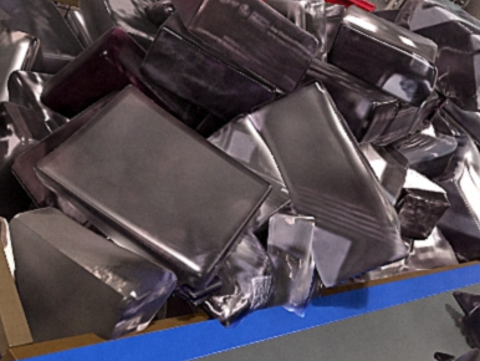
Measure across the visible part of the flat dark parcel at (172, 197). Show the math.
Real size ≈ 29.2 cm
Endpoints: (86, 123), (231, 247)
Apparent size = sqrt((231 - 86)^2 + (247 - 123)^2) = 191 px
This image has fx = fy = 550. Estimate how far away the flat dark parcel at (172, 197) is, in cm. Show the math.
Depth = focal length * real size / apparent size = 550 * 29.2 / 191 = 84.1 cm
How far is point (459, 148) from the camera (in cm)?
161.3
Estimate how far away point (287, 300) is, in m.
0.903
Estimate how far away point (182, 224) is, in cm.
78.9
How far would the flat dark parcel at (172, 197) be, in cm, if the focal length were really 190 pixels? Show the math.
Depth = focal length * real size / apparent size = 190 * 29.2 / 191 = 29.0 cm
